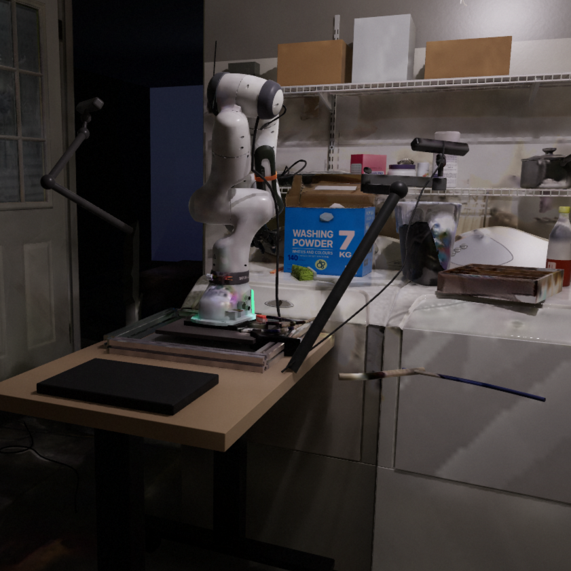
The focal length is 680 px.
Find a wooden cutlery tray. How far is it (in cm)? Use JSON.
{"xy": [523, 280], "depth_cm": 185.8}
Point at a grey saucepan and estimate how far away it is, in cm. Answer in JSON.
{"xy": [535, 176], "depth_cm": 234.1}
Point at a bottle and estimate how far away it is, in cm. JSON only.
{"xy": [565, 251], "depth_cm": 210.6}
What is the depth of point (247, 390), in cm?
152.6
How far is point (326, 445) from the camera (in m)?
2.144
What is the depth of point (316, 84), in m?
2.602
